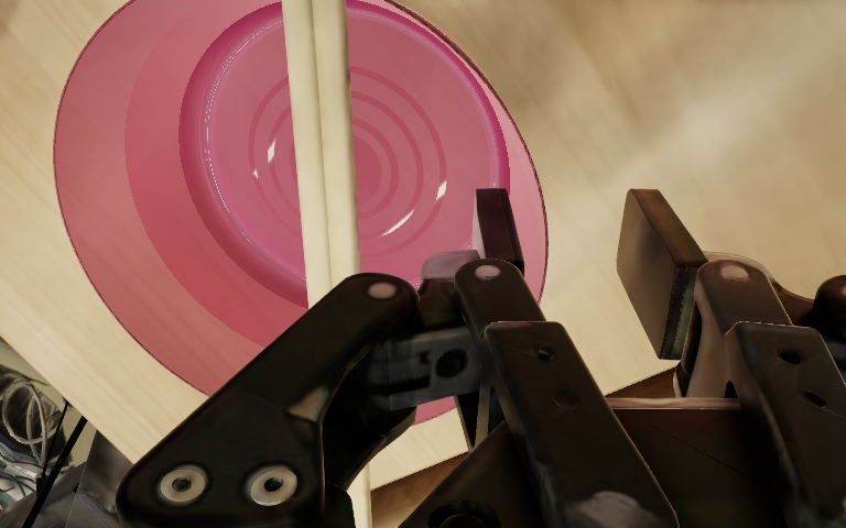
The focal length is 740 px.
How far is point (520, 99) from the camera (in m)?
0.192
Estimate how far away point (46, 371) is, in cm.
28.3
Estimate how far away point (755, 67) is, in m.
0.176
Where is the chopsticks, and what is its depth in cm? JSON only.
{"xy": [324, 61], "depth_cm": 14.4}
